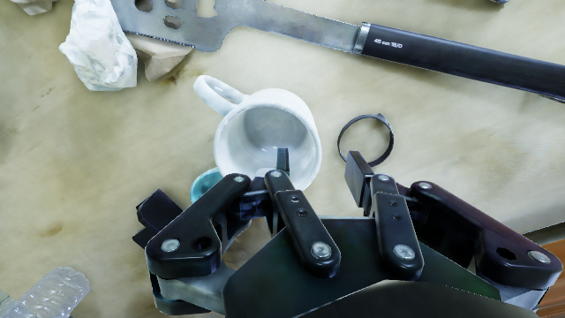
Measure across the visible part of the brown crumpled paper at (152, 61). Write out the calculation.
Actual size ~ 4.1 cm
Edge pixels: (148, 81), (158, 39)
Size in pixels = sqrt((158 - 148)**2 + (81 - 39)**2) = 43 px
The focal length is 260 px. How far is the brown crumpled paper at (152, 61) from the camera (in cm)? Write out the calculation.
Distance = focal length * actual size / size in pixels = 260 * 4.1 / 43 = 24.8 cm
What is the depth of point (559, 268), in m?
0.082
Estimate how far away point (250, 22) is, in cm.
24.5
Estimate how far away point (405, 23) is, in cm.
23.9
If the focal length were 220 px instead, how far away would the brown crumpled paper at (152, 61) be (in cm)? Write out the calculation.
Distance = focal length * actual size / size in pixels = 220 * 4.1 / 43 = 21.0 cm
